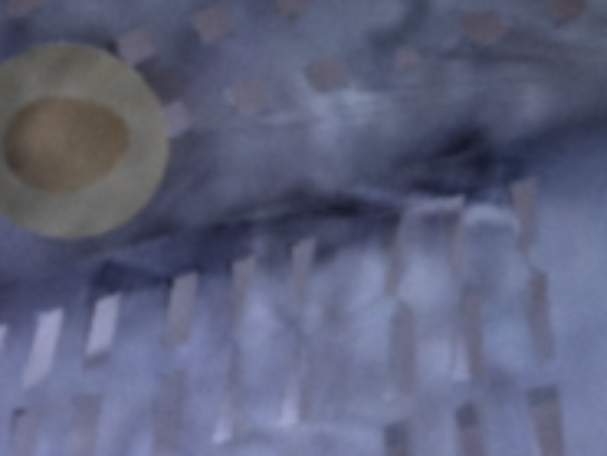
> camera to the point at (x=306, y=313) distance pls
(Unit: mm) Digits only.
449
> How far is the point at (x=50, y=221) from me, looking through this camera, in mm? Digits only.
466
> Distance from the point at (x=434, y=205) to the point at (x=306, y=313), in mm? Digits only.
43
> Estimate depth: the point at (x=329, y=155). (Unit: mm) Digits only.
481
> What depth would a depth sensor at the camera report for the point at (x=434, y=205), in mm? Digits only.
466
